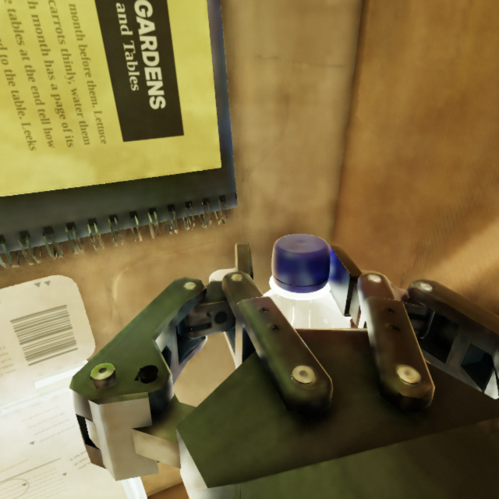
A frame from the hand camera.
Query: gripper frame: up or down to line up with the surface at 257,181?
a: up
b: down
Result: a
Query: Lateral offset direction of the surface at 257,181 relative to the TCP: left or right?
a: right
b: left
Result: b
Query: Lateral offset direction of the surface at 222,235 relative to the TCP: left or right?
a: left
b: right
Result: a
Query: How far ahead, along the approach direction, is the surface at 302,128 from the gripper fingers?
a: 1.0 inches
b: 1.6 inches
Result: a
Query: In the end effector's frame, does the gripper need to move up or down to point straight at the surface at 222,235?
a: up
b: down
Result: a
